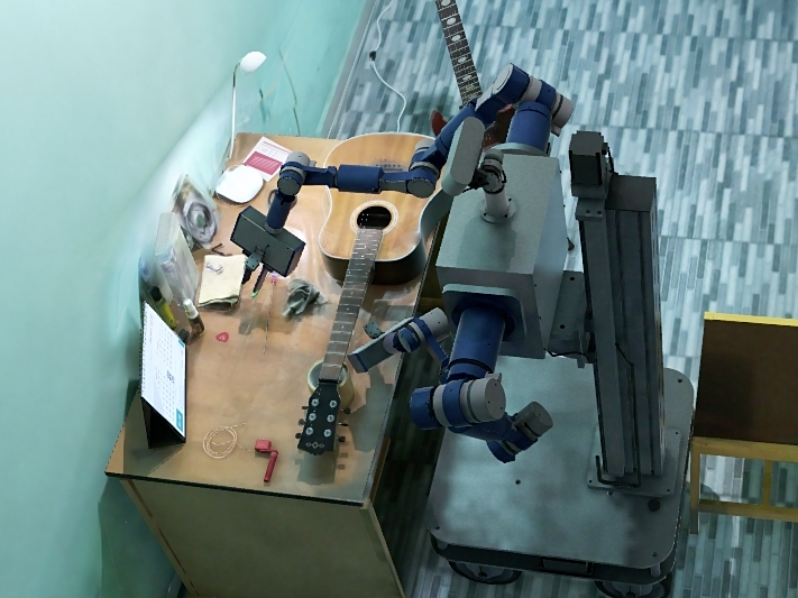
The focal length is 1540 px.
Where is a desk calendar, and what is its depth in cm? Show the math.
Pixel: (172, 428)
Edges: (162, 319), (162, 446)
Span in pixels = 446 - 319 = 127 px
Real span: about 27.6 cm
Distance = focal length * real span / span in pixels = 1540 * 27.6 / 127 = 334.7 cm
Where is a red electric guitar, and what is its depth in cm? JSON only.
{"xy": [452, 24], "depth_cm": 393.9}
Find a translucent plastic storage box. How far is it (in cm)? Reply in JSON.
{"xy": [171, 239], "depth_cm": 338.0}
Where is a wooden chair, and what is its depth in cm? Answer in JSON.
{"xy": [771, 392], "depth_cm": 345.2}
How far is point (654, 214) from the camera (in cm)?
276.5
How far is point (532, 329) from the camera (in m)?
2.865
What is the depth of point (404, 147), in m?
3.636
